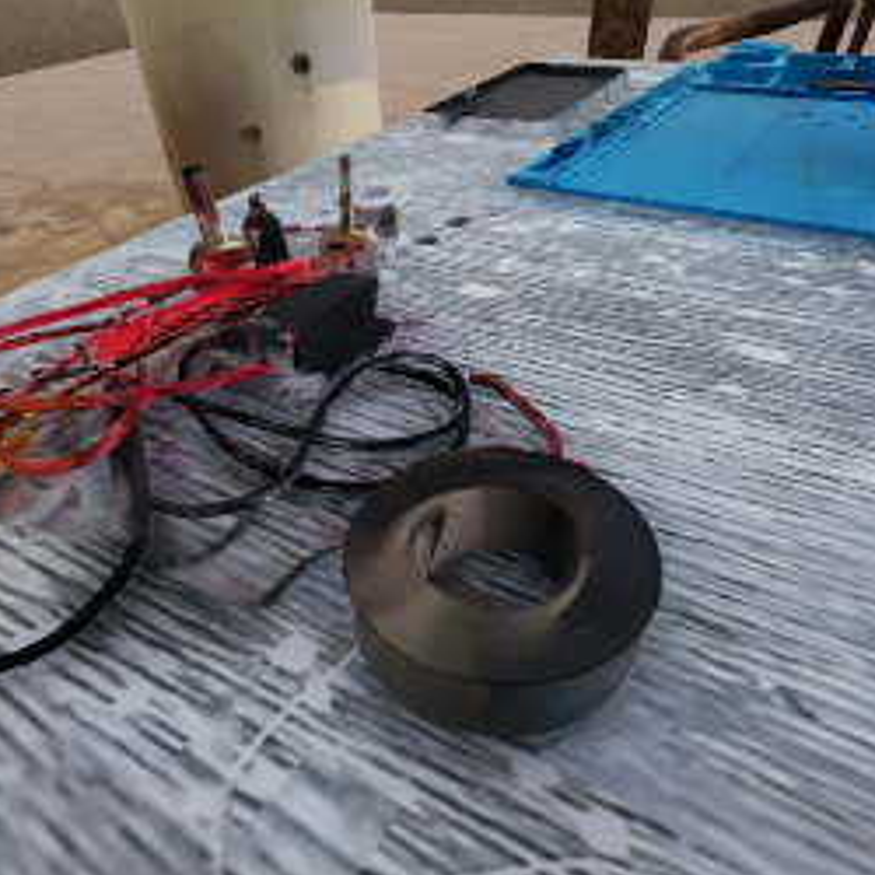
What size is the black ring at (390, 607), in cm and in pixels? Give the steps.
Actual size ≈ 5.6 cm
Edge pixels: (347, 593), (661, 593)
Size in pixels = 661 − 347 = 314 px
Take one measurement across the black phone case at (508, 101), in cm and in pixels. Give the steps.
Actual size ≈ 11.0 cm
Edge pixels: (438, 101), (601, 101)
Size in pixels = 601 − 438 = 163 px
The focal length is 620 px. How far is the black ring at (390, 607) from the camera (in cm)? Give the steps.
Depth = focal length × actual size ÷ size in pixels = 620 × 5.6 ÷ 314 = 11.1 cm
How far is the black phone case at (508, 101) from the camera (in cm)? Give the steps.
Depth = focal length × actual size ÷ size in pixels = 620 × 11.0 ÷ 163 = 41.8 cm
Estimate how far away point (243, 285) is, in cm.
21.7
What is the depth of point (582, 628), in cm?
10.5
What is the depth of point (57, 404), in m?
0.158
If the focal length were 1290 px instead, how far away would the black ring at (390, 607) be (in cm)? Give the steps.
Depth = focal length × actual size ÷ size in pixels = 1290 × 5.6 ÷ 314 = 23.0 cm
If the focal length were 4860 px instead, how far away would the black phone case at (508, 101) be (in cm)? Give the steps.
Depth = focal length × actual size ÷ size in pixels = 4860 × 11.0 ÷ 163 = 328.0 cm
